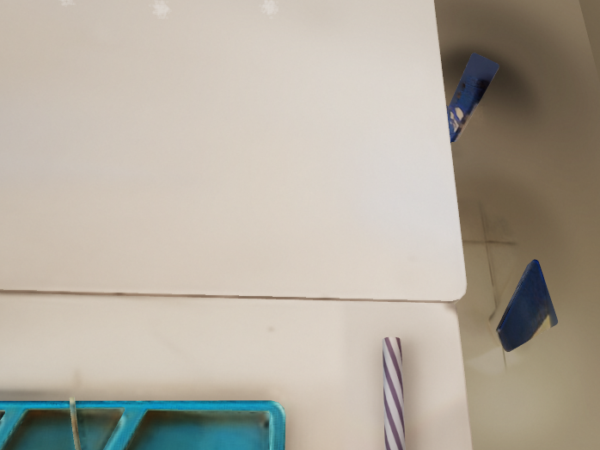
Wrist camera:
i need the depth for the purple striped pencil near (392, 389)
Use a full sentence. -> Measured from the camera, the purple striped pencil near (392, 389) is 7.0 inches away.
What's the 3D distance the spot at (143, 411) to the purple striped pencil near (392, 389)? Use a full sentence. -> The estimated distance from the purple striped pencil near (392, 389) to the spot at (143, 411) is 3.4 inches.
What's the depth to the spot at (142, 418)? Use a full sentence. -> By my estimate, the spot at (142, 418) is 6.5 inches from the camera.
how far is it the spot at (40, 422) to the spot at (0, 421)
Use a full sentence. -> Taking depth into account, the spot at (40, 422) and the spot at (0, 421) are 0.4 inches apart.
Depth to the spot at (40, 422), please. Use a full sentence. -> Measured from the camera, the spot at (40, 422) is 6.4 inches away.
